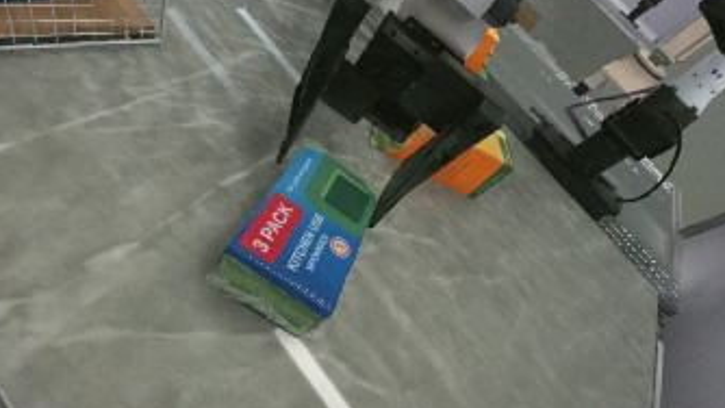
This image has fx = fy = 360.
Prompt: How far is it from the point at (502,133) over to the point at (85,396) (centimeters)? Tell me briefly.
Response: Roughly 47.4 centimeters in a straight line.

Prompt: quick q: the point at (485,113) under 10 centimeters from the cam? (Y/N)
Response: N.

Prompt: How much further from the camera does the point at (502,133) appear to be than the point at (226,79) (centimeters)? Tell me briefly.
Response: Something like 11.5 centimeters.

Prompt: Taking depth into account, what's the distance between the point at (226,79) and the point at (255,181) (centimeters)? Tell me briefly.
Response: About 12.4 centimeters, straight-line.

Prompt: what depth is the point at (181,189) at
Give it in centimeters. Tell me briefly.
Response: 26.4 centimeters from the camera.

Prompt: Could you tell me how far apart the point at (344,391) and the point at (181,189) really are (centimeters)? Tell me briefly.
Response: approx 19.3 centimeters

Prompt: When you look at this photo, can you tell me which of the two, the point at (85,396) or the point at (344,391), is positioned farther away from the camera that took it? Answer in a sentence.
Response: The point at (344,391) is further away.

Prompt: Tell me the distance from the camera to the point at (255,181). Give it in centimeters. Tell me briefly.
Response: Depth: 30.7 centimeters.

